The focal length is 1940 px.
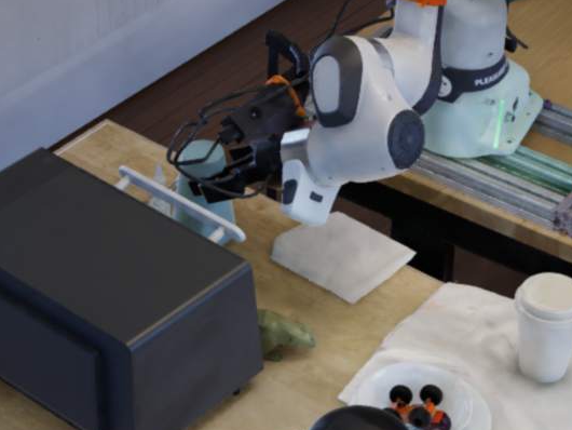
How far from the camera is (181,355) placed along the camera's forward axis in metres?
2.217

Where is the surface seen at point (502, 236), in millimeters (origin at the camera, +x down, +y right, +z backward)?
(30, 311, -2793)

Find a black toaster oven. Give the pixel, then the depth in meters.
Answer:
[117,364], 2.166 meters

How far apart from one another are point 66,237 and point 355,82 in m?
0.391

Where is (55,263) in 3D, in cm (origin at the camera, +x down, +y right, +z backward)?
(5.5, -26.6, -224.5)

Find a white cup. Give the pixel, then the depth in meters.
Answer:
[543, 344], 2.352 meters

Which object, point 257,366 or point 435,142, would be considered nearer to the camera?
point 257,366

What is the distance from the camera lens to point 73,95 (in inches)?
172.16

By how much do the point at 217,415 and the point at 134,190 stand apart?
47.4 cm

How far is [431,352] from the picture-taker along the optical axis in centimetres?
244.2

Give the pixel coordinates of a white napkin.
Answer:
[352,267]

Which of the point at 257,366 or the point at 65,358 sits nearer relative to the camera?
the point at 65,358

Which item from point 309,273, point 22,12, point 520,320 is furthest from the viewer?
point 22,12

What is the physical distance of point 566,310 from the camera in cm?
232.3

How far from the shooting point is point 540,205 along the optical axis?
2717 millimetres

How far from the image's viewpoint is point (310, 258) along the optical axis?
8.497 feet

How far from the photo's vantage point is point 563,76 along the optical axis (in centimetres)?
305.4

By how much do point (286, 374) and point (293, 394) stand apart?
0.126ft

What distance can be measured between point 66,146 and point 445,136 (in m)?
0.545

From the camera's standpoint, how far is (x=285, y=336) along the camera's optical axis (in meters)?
2.412
